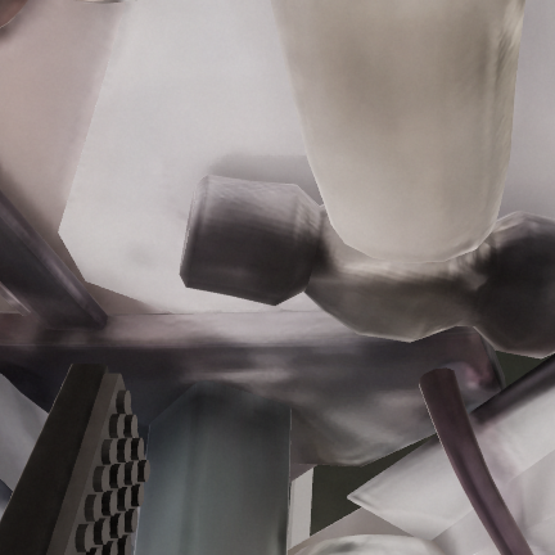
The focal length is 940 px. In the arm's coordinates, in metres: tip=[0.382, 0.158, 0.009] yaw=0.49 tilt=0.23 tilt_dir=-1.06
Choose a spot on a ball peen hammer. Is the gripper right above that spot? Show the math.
Ball peen hammer: pixel (398, 130)
Where the gripper would land: (404, 189)
Error right in the picture ≈ -0.001 m
Error up in the picture ≈ 0.013 m
Picture right, in the arm's axes = (cos(yaw), sin(yaw)) = (cos(0.49), sin(0.49)) = (0.882, 0.471)
Picture up, in the arm's axes = (-sin(yaw), cos(yaw)) = (-0.471, 0.882)
Move = error right × picture right + error up × picture up = -0.001 × (0.882, 0.471) + 0.013 × (-0.471, 0.882) = (-0.007, 0.011) m
Goal = tip + move = (0.382, 0.158) + (-0.007, 0.011) = (0.375, 0.169) m
Length of the move = √((-0.007)² + 0.011²) = 0.013 m
Lined up (within 0.02 m)? 0.013 < 0.02, so yes
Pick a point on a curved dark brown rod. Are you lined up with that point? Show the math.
Curved dark brown rod: pixel (432, 386)
Where the gripper would land: (404, 189)
Error right in the picture ≈ 0.007 m
Error up in the picture ≈ -0.082 m
Picture right, in the arm's axes = (cos(yaw), sin(yaw)) = (cos(0.49), sin(0.49)) = (0.882, 0.471)
Picture up, in the arm's axes = (-sin(yaw), cos(yaw)) = (-0.471, 0.882)
Move = error right × picture right + error up × picture up = 0.007 × (0.882, 0.471) + (-0.082) × (-0.471, 0.882) = (0.045, -0.069) m
Goal = tip + move = (0.382, 0.158) + (0.045, -0.069) = (0.427, 0.089) m
Length of the move = √(0.045² + (-0.069)²) = 0.082 m
Lined up (within 0.02 m)? 0.082 ≥ 0.02, so no
